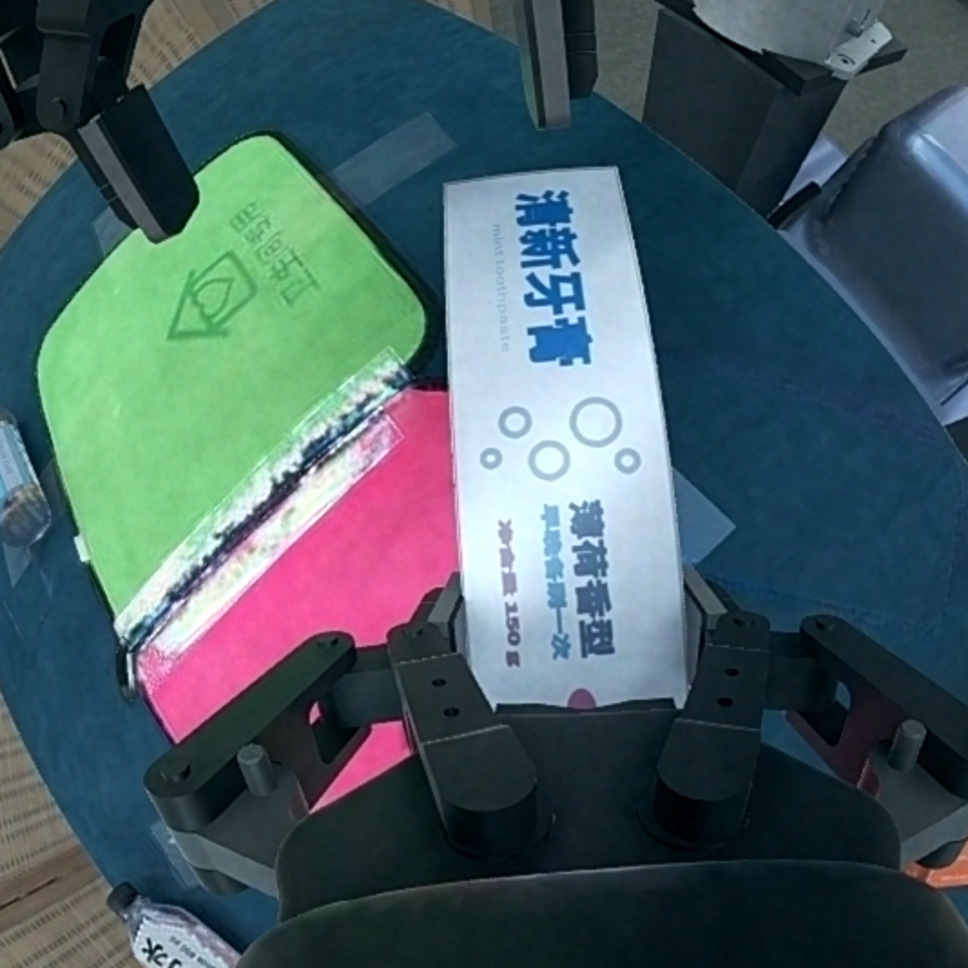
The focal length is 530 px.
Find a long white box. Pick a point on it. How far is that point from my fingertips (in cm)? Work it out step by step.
Where the fingertips would meet: at (573, 602), depth ≈ 15.1 cm
Long white box: at (566, 394), depth ≈ 13.6 cm
Forward = object depth - fingertip depth = 13.6 - 15.1 = -1.5 cm
Right of the fingertips ≈ -0.3 cm
Down from the fingertips ≈ -5.8 cm
Total distance = √(forward² + right² + down²) = √((-1.5)² + (-0.3)² + (-5.8)²) = 6.0 cm
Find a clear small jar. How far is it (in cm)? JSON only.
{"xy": [31, 510], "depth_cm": 26.1}
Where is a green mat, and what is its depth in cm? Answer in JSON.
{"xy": [174, 419], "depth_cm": 28.6}
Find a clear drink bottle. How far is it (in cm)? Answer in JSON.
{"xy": [178, 938], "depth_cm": 20.3}
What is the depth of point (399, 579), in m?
0.264
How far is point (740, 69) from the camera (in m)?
0.314
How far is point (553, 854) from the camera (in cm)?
5.2
